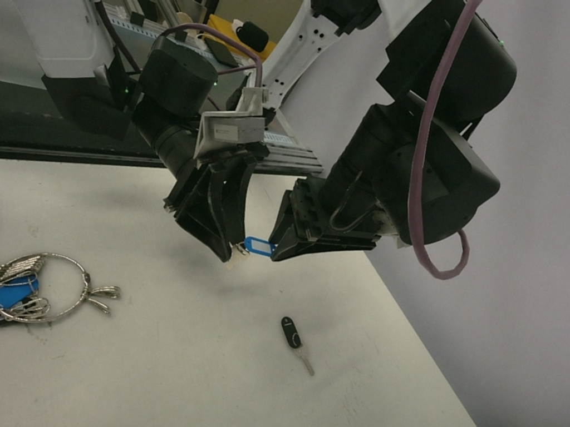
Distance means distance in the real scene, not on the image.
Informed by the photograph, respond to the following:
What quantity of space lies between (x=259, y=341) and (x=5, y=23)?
0.716 metres

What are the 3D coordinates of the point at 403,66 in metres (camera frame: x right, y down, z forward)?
(0.085, -0.106, 0.213)

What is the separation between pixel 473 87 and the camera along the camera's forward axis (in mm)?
205

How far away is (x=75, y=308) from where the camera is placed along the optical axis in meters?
0.327

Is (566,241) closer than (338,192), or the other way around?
(338,192)

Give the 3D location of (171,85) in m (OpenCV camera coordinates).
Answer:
(-0.119, -0.135, 0.311)

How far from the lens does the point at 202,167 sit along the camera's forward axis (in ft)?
1.019

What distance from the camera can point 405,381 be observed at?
529 mm

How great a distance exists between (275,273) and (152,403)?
0.259 meters

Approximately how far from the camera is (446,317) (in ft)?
2.160

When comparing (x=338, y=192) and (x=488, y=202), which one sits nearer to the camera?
(x=338, y=192)

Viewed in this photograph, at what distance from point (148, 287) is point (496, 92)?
16.31 inches

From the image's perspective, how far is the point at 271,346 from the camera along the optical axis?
0.427 meters

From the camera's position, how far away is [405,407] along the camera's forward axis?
492 mm

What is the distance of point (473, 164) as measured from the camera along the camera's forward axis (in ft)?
0.587

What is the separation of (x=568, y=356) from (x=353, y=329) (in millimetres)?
375

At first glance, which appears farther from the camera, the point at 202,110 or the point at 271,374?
the point at 202,110

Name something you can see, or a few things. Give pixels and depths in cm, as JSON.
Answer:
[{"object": "black slab", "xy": [219, 48], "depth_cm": 97.5}, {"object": "silver keyring", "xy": [13, 271], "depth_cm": 30.8}, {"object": "loose key", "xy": [292, 335], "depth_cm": 45.2}]
